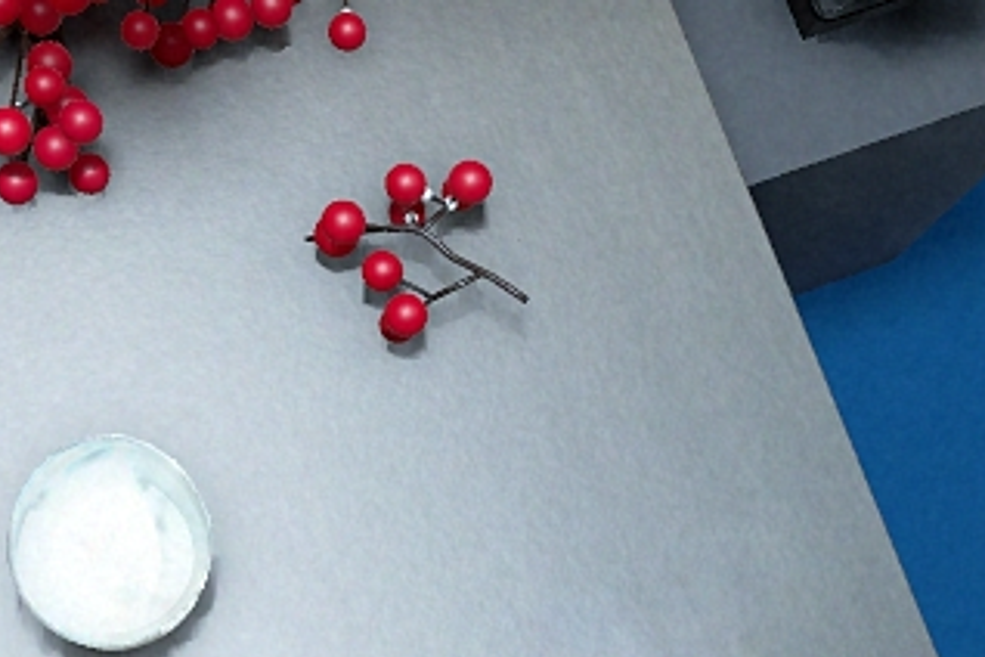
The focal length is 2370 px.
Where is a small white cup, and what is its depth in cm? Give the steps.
Position in the image: (103, 568)
Opposite edges: (77, 640), (144, 440)
Size in the image = √((144 - 77)² + (640 - 440)²) = 211 px
True size ≈ 6.2 cm
Depth = focal length · true size / size in the image = 2370 · 6.2 / 211 = 69.6 cm
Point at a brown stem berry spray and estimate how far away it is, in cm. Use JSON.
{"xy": [339, 243], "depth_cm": 72.5}
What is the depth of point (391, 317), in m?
0.725
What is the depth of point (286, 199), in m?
0.753
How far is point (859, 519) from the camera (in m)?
0.770
